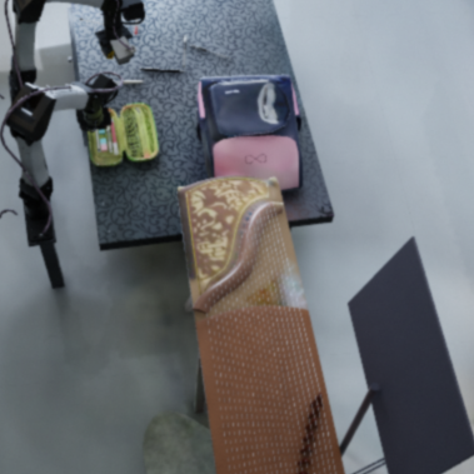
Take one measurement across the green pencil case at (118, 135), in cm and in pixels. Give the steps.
Physical size ~ 21.5 cm
Opposite edges: (89, 139), (156, 130)
Apparent size = sqrt((156 - 89)**2 + (139 - 130)**2) = 68 px
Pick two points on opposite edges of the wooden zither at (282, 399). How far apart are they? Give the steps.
Physical size ~ 30.0 cm
Opposite edges: (207, 415), (326, 391)
Apparent size = sqrt((326 - 207)**2 + (415 - 391)**2) = 121 px
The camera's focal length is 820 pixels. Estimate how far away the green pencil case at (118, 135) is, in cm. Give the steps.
Distance from the camera = focal length * physical size / apparent size = 820 * 21.5 / 68 = 259.3 cm
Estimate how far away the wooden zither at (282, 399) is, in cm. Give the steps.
Distance from the camera = focal length * physical size / apparent size = 820 * 30.0 / 121 = 203.3 cm
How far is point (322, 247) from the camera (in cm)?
301.6
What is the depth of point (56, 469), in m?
2.518
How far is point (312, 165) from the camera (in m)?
2.661
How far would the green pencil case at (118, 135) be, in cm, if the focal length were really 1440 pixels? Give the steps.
Distance from the camera = focal length * physical size / apparent size = 1440 * 21.5 / 68 = 455.3 cm
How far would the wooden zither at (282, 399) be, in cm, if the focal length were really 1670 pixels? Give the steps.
Distance from the camera = focal length * physical size / apparent size = 1670 * 30.0 / 121 = 414.0 cm
